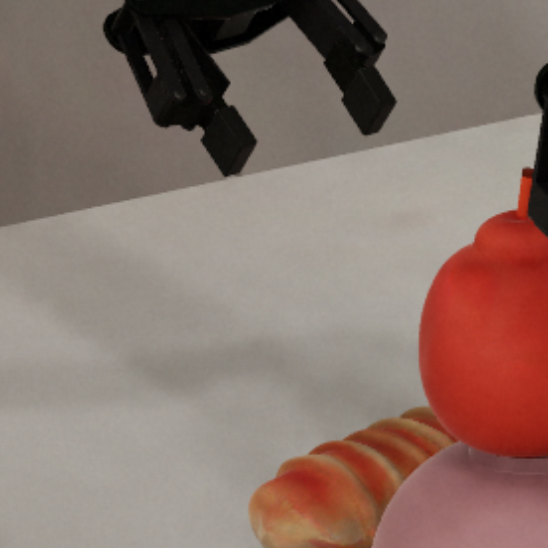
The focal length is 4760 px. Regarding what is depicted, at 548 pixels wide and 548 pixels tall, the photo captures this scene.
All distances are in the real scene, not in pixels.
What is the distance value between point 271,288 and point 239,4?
40.8cm

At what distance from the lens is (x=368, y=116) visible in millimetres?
1746

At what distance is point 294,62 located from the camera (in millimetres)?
2727

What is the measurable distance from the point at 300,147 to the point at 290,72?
0.044m

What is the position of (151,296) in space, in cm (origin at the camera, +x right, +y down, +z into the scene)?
(-5.5, 1.0, 214.0)

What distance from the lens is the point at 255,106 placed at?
110.26 inches

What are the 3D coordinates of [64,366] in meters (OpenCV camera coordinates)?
(-0.090, 0.040, 2.051)

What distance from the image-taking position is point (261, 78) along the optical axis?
2.783 m

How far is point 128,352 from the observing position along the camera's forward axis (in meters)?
2.061

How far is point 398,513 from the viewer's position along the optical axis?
1.652 m

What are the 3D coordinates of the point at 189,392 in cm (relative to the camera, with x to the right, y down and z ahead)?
(-3.5, 5.0, 199.6)

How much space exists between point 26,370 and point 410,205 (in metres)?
0.266

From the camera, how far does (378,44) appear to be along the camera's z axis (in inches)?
69.23

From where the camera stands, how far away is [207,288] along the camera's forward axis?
84.35 inches

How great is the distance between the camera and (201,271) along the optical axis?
2.172 m
